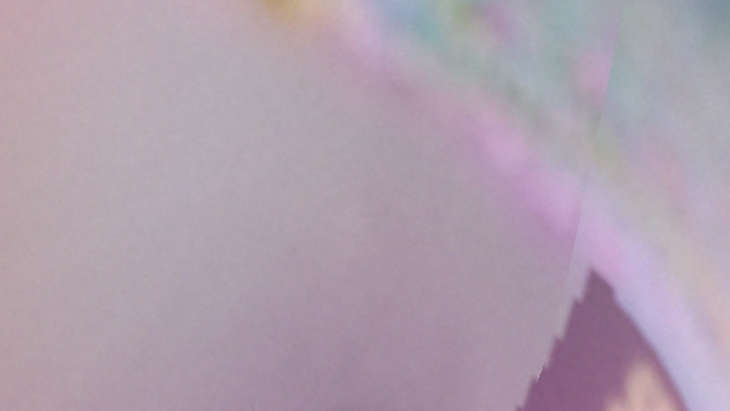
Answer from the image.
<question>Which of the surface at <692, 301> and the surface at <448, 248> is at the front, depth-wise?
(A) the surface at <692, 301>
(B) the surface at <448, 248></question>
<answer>A</answer>
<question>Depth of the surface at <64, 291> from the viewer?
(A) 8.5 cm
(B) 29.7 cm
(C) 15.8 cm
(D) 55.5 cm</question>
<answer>A</answer>
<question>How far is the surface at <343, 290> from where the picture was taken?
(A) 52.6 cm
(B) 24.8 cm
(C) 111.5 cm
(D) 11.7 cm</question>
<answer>D</answer>
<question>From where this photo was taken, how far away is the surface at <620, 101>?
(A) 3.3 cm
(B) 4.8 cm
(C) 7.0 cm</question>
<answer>C</answer>
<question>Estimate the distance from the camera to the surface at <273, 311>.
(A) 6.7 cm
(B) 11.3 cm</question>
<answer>B</answer>
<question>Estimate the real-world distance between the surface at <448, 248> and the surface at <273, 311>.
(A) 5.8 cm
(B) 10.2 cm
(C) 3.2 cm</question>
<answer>C</answer>
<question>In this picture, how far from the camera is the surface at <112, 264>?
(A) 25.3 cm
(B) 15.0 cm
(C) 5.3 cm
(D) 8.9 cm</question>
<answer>D</answer>
